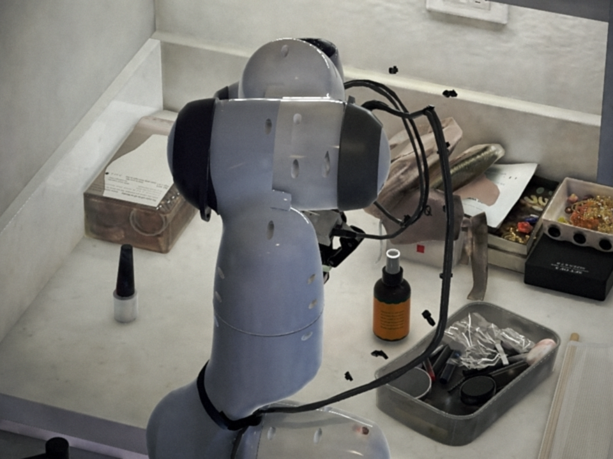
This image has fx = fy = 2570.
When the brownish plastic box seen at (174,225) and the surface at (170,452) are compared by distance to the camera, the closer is the surface at (170,452).
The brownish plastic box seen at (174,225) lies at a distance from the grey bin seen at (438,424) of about 0.52 m.
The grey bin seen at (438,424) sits 3.10 m from the camera.
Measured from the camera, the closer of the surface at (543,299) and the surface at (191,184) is the surface at (191,184).
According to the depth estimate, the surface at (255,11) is 3.54 m from the camera.
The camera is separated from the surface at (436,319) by 3.31 m.
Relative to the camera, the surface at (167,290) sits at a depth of 3.37 m.
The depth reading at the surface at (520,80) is 3.45 m.
